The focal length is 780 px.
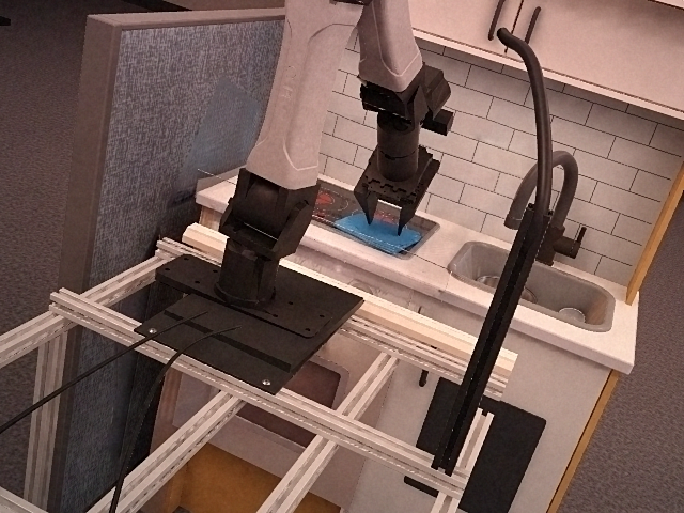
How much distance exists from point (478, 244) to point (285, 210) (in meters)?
0.521

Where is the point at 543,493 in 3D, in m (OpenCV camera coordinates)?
(0.290, 0.340, 1.119)

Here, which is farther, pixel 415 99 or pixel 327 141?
pixel 327 141

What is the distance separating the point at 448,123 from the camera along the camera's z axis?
1.114 m

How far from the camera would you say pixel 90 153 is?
1042mm

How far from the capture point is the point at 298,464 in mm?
694

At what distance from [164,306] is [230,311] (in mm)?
579

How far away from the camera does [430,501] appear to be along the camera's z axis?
119.5 cm

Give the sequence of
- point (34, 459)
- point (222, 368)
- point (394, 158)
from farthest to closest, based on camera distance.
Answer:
1. point (394, 158)
2. point (34, 459)
3. point (222, 368)

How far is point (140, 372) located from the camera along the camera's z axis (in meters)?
1.401

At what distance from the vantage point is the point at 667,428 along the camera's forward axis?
7.163ft

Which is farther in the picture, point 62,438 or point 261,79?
point 261,79

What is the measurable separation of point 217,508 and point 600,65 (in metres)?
1.000

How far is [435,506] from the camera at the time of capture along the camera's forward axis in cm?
68.9

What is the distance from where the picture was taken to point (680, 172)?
3.785 feet

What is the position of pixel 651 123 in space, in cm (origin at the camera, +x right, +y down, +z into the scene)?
(46.5, -20.0, 117.1)

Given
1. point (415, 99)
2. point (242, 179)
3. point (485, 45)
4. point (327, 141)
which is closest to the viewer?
point (242, 179)

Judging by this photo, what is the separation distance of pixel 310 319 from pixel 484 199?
0.539 m

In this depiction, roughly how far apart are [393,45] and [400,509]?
0.718m

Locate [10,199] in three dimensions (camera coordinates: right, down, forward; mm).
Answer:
(-1050, -181, 2464)

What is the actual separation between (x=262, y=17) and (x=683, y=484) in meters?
1.523

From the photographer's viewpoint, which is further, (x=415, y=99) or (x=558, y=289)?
(x=558, y=289)

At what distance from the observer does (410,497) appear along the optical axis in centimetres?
120.5
